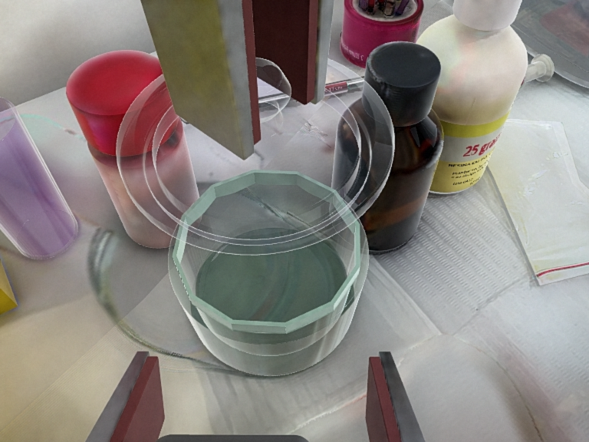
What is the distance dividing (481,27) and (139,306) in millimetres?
171

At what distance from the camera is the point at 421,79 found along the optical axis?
16.5 centimetres

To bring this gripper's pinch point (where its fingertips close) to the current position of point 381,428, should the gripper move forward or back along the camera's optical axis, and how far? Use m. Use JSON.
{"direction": "back", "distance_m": 0.026}

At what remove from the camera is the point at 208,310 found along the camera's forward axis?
0.544ft

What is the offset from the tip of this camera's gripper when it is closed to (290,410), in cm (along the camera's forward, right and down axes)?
(3.3, 0.8, 1.9)

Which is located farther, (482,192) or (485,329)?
(482,192)

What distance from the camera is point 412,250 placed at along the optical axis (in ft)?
0.753

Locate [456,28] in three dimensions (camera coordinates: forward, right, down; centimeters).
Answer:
(19.4, 6.1, -7.3)

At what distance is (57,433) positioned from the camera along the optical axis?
18.6 centimetres

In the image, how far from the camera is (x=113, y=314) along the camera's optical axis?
213 millimetres

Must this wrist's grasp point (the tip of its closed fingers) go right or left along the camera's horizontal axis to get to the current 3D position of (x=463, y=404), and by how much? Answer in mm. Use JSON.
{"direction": "right", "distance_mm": 71}

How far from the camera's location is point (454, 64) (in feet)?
0.637

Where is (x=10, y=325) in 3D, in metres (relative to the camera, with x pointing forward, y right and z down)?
(0.210, -0.115, 0.043)

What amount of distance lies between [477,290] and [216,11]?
0.561 ft

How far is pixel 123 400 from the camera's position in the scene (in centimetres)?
13.2

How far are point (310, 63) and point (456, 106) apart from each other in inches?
4.01

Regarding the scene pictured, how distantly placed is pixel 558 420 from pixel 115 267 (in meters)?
0.185

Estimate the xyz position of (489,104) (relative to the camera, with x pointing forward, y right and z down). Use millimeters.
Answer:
(200, 76, -45)

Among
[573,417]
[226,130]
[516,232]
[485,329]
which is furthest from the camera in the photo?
[516,232]

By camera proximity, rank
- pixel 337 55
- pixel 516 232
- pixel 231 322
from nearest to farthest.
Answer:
pixel 231 322, pixel 516 232, pixel 337 55

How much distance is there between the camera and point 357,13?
11.16 inches

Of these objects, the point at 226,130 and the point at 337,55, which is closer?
the point at 226,130

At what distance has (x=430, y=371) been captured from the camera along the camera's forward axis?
0.198 meters

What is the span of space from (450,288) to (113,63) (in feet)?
0.521

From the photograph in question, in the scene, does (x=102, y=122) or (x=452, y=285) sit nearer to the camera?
(x=102, y=122)

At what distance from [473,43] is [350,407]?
0.465 ft

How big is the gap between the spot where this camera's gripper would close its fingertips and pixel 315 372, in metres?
0.045
